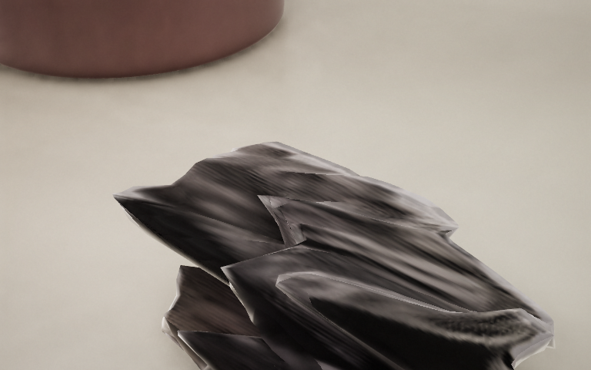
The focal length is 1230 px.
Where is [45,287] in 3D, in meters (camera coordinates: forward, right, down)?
(0.397, -0.081, 0.033)

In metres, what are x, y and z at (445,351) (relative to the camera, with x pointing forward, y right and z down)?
(0.296, 0.036, 0.040)

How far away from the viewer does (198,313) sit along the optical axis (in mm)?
354

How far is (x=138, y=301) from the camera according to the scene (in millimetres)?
388

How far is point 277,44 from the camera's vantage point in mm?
573

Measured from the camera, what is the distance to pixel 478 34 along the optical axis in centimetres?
57.7

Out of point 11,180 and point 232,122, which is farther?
point 232,122

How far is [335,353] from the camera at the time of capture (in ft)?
1.01

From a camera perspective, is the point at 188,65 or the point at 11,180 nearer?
the point at 11,180

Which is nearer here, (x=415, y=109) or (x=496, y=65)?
(x=415, y=109)

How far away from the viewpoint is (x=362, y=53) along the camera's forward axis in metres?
0.56

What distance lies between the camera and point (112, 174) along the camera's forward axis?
46.4 cm

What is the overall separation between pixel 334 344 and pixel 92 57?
264mm

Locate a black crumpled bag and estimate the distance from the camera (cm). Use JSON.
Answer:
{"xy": [314, 280], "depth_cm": 29.2}

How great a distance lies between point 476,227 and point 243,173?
0.380 ft

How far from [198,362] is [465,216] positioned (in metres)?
0.12

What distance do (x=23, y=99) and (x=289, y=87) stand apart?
0.376 feet

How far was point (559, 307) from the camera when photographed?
37.9 centimetres
